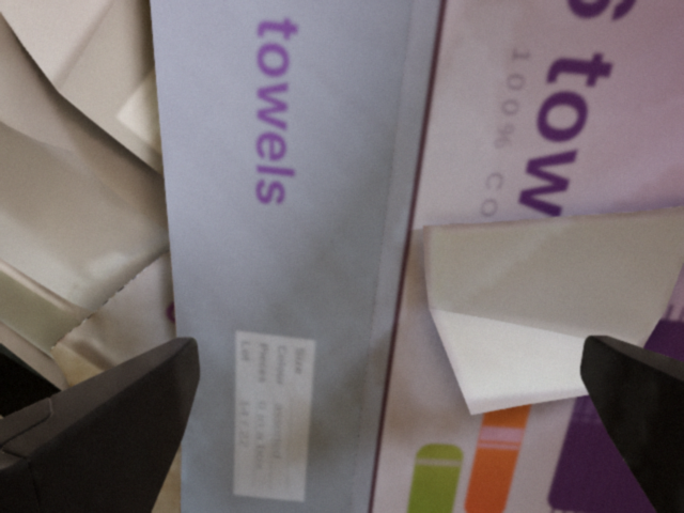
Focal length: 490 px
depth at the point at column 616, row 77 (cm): 15
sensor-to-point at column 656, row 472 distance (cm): 9
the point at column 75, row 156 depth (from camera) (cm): 22
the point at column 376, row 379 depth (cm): 20
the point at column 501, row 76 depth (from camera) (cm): 15
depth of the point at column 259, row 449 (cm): 21
